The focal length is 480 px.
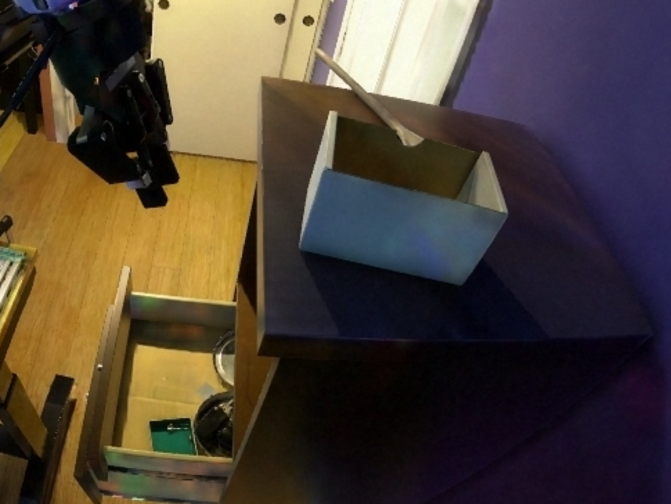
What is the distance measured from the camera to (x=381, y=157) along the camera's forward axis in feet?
1.349

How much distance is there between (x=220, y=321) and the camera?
872 mm

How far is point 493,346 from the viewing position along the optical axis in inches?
15.07

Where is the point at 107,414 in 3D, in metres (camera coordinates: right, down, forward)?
(-0.325, 0.247, 0.630)

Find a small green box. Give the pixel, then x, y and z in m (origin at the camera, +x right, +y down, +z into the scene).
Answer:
(159, 445), at (-0.271, 0.317, 0.702)

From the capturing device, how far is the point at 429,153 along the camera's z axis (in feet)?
1.333

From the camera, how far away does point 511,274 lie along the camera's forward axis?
1.421 feet

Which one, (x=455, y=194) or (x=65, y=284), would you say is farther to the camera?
(x=65, y=284)

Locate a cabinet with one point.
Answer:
(393, 414)

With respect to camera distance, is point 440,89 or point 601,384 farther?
point 440,89

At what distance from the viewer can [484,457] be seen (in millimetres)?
648

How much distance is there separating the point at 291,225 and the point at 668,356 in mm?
422

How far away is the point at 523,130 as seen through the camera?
65.6 centimetres

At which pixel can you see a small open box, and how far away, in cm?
(389, 216), 35.1 cm

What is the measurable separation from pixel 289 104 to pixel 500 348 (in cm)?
34.5

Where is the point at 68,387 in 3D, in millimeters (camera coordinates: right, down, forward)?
(-917, 499, 1479)

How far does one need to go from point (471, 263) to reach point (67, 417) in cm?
170.3

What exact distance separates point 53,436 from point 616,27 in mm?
1764

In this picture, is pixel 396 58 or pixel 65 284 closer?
pixel 396 58

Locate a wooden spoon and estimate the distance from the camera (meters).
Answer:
(407,139), 0.526 meters

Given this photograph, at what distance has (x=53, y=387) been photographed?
4.770ft
